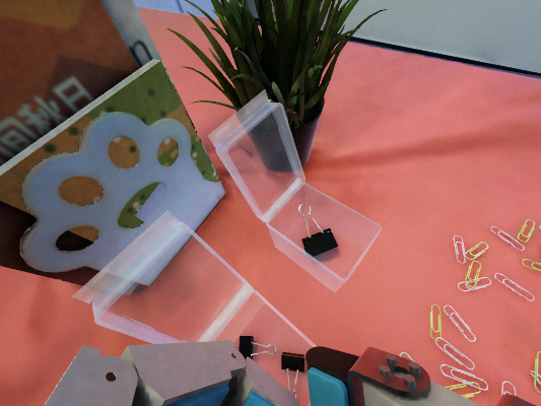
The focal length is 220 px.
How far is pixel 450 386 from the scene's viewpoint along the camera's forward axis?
162 mm

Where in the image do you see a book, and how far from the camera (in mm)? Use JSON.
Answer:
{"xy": [158, 91], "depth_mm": 146}

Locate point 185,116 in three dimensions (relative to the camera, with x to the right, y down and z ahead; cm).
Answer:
(-6.9, -6.9, 17.3)

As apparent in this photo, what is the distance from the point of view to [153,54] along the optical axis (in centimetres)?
15.6

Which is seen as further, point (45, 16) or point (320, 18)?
point (320, 18)

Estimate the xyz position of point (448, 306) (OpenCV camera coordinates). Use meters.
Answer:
(0.144, 0.084, 0.188)

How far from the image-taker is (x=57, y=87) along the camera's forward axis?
0.11m

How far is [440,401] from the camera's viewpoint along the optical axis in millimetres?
77

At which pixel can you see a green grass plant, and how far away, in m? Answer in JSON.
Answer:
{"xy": [288, 57], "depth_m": 0.170}

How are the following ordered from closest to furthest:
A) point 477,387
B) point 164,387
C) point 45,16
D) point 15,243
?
point 164,387 → point 45,16 → point 15,243 → point 477,387

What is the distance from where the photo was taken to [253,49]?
0.16 m

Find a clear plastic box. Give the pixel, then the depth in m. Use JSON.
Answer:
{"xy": [167, 279], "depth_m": 0.118}

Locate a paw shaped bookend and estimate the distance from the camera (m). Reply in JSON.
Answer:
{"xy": [56, 215], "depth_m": 0.125}

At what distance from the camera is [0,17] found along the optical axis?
0.09m

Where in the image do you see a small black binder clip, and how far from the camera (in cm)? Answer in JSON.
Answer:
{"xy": [247, 350], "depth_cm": 18.2}

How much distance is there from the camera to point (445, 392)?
3.18 inches

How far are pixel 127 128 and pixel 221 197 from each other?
0.14 meters

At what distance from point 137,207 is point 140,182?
0.02 m

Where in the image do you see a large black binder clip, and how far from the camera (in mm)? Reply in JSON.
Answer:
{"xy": [314, 245], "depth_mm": 214}

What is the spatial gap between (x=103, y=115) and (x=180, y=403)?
0.469 ft

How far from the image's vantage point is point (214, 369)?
8.8 centimetres

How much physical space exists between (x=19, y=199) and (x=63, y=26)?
0.290 feet
